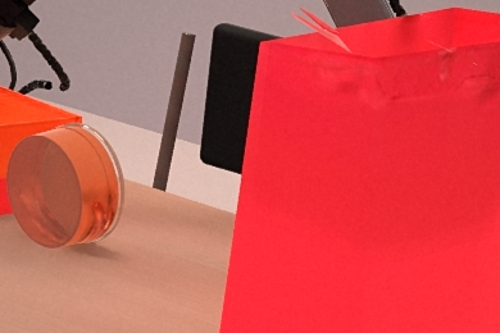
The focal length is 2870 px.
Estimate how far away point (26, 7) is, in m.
2.758
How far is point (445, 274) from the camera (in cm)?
222.3
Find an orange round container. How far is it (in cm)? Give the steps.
Position in the image: (55, 162)
Edge pixels: (44, 132), (78, 243)
Apparent span = sqrt((78 - 44)^2 + (243 - 132)^2) = 116 px
True span ≈ 10.8 cm
Distance = focal length * true span / apparent span = 2870 * 10.8 / 116 = 267.2 cm
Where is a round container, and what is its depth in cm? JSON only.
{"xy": [99, 137], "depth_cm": 265.5}
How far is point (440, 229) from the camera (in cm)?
220.3
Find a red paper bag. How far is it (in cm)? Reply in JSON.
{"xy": [375, 131], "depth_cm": 211.1}
